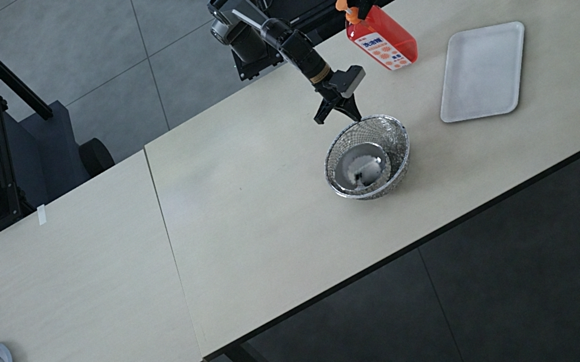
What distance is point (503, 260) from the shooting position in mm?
5035

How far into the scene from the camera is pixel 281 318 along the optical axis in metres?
4.315

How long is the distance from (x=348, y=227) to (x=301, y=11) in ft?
2.320

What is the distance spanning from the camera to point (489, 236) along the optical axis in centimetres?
509.9

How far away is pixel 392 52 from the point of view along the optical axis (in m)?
4.437

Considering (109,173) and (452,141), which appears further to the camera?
(109,173)

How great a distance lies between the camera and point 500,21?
14.598 ft

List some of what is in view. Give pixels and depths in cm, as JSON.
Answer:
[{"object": "orange soap bottle", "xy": [391, 50], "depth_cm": 442.8}, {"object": "white tray", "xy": [467, 82], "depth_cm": 439.6}, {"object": "silver mesh strainer bowl", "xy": [341, 193], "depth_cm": 430.8}, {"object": "small shiny steel bowl", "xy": [364, 174], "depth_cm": 438.3}]

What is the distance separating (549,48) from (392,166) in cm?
45.1

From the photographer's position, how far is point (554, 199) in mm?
5060

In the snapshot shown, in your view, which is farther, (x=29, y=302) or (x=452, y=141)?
(x=29, y=302)

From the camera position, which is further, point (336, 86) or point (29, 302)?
point (29, 302)

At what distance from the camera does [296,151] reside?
4544 mm

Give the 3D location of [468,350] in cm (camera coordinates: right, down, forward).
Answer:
(46.9, 44.5, 493.9)

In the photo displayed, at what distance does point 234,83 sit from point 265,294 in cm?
161.3

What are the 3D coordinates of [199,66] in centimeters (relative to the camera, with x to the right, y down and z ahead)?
(-28.9, -36.4, 598.0)

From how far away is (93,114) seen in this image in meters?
6.098

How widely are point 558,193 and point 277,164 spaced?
0.913 meters
